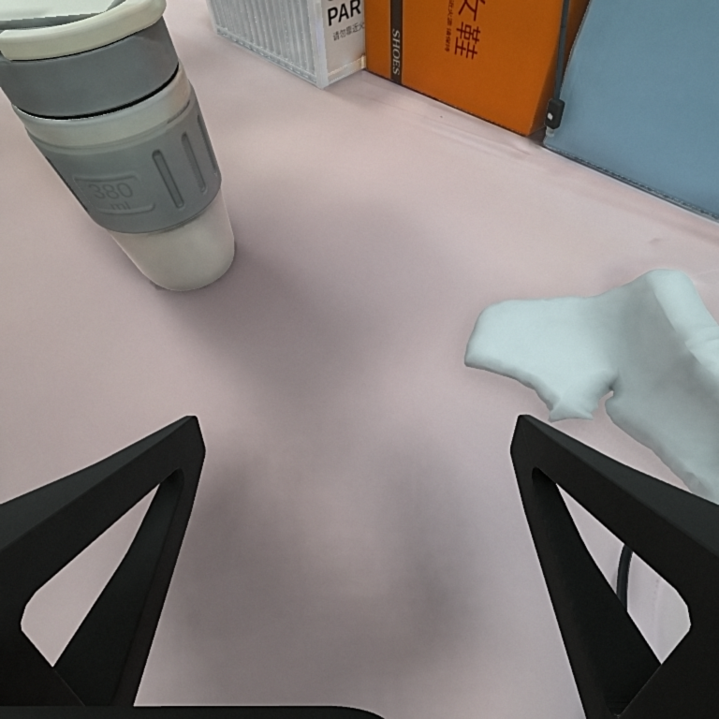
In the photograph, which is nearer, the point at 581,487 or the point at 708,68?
the point at 581,487

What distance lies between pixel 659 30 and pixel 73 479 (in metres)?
0.378

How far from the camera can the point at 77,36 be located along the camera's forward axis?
0.153 m

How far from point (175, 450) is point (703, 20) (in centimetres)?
36.1

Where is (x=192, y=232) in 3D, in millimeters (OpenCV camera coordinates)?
(-98, -74, 239)

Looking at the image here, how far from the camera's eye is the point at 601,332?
0.675 feet

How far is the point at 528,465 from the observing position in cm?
10.7

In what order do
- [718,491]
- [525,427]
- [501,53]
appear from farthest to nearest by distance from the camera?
[501,53] → [718,491] → [525,427]

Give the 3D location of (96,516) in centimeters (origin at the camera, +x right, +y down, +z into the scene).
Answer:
(-4.7, 2.8, 7.2)

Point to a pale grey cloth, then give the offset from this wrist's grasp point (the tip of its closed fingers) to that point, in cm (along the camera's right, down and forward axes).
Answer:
(643,352), offset (12.8, -2.4, 6.6)

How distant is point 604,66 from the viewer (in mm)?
287

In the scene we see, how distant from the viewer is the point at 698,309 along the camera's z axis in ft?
0.551

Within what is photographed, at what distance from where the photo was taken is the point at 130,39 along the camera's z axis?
6.50 inches

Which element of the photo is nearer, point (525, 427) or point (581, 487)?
point (581, 487)

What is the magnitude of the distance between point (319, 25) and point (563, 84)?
22.7 centimetres

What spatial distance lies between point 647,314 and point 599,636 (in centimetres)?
14.7

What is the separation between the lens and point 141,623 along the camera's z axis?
87mm

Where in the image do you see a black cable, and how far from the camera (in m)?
(557,113), 0.318 m

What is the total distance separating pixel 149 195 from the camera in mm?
207
